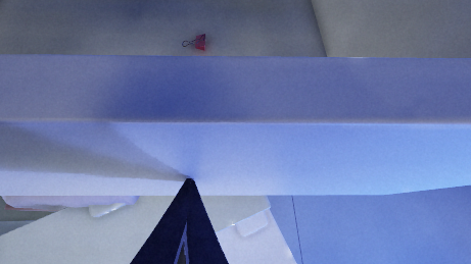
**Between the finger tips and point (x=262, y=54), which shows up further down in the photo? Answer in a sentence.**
The finger tips are further down in the photo.

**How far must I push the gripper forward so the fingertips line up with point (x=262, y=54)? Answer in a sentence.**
Looking down the gripper's axis, the fingertips are behind point (x=262, y=54) by 151 millimetres.

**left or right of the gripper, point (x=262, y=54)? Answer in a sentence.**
To line up with point (x=262, y=54), the gripper must shift right.

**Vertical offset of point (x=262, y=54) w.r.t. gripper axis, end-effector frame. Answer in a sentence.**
The up/down move of the end effector in its own frame that lines it up with point (x=262, y=54) is 18 millimetres up.

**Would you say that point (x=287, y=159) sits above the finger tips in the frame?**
Yes.

